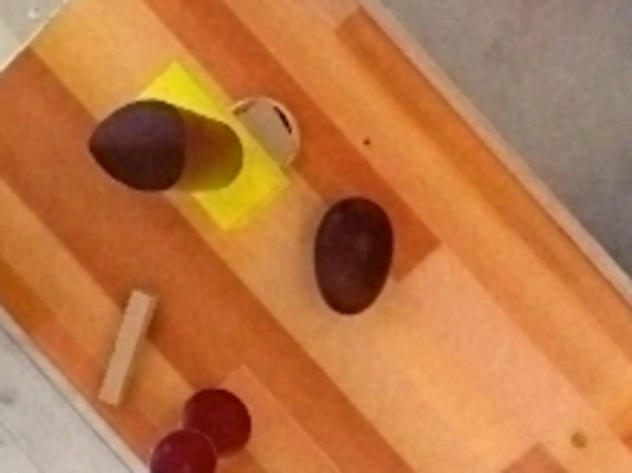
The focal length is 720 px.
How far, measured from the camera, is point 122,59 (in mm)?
375

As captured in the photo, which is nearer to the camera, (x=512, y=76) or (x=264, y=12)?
(x=264, y=12)

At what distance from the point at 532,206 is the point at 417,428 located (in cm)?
12.8

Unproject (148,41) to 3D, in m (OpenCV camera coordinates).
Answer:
(-0.086, -0.099, 0.373)

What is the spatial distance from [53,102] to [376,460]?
0.253 metres

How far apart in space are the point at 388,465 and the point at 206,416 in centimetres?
9.9

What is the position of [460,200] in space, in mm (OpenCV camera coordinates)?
(72, -18, 359)

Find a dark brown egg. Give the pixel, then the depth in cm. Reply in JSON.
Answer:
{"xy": [359, 237], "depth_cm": 32.7}

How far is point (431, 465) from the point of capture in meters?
0.369

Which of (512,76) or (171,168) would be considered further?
(512,76)

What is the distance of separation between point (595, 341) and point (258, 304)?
0.565 feet

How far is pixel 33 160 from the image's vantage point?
0.385 meters

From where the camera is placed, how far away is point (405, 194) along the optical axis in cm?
36.2

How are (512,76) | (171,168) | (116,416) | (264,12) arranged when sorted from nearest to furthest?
(171,168) → (264,12) → (116,416) → (512,76)

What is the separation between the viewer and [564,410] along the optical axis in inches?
14.12

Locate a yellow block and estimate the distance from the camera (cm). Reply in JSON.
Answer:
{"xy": [269, 180], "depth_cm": 26.8}

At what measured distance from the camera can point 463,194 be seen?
0.358 metres

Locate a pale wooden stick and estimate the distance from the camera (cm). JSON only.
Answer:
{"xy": [111, 385], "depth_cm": 37.5}

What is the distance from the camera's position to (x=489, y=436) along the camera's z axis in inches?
14.34

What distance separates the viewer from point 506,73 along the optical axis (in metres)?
0.872
